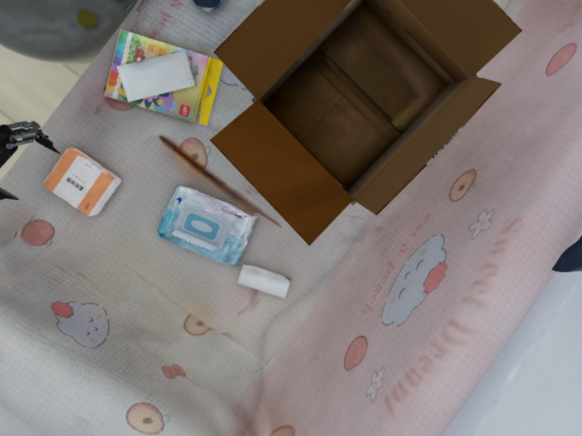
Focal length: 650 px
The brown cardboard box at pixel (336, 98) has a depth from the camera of 1.27 meters.
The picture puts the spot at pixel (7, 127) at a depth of 1.08 meters.
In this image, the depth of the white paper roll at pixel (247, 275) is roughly 1.29 meters.
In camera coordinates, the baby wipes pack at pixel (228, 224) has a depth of 1.28 meters.
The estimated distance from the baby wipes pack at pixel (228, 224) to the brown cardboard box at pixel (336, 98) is 0.32 meters.
